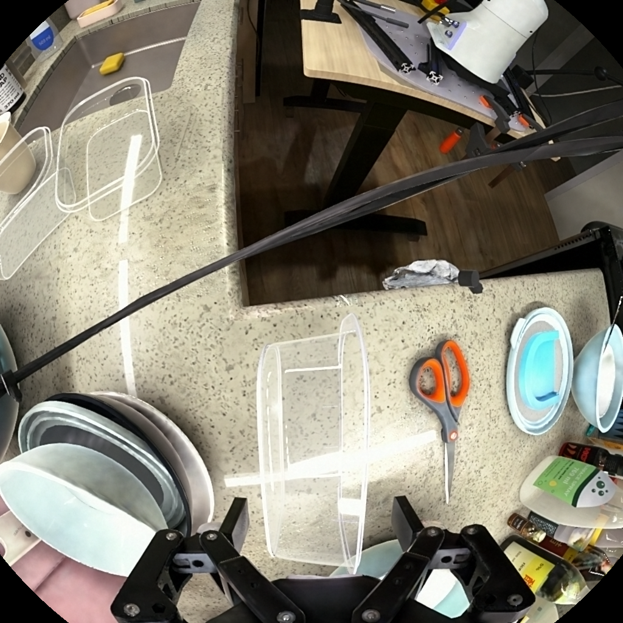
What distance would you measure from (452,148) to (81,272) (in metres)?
1.99

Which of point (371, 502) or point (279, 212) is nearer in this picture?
point (371, 502)

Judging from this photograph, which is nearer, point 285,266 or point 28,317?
point 28,317

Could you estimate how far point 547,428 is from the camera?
0.28 m

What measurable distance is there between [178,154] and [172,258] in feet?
0.43

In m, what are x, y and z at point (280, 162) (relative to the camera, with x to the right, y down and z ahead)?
(-0.152, -0.737, 1.200)

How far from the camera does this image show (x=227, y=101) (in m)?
0.28

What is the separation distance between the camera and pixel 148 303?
12.1cm

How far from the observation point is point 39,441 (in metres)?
0.12

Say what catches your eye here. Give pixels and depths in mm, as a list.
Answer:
- lid [563,365]: 309 mm
- light blue bowl [104,502]: 91 mm
- clear plastic container [309,421]: 132 mm
- clear tub [90,170]: 232 mm
- spray bottle [556,495]: 205 mm
- orange handled scissors [446,409]: 253 mm

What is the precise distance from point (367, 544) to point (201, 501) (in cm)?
19.8

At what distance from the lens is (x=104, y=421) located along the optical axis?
0.13 m

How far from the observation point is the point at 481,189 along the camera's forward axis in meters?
1.41

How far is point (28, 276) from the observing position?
205 millimetres

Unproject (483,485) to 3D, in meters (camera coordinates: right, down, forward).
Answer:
(0.234, 0.236, 0.265)

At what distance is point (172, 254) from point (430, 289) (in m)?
0.28

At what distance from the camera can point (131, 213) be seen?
0.782 feet

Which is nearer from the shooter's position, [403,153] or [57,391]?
[57,391]
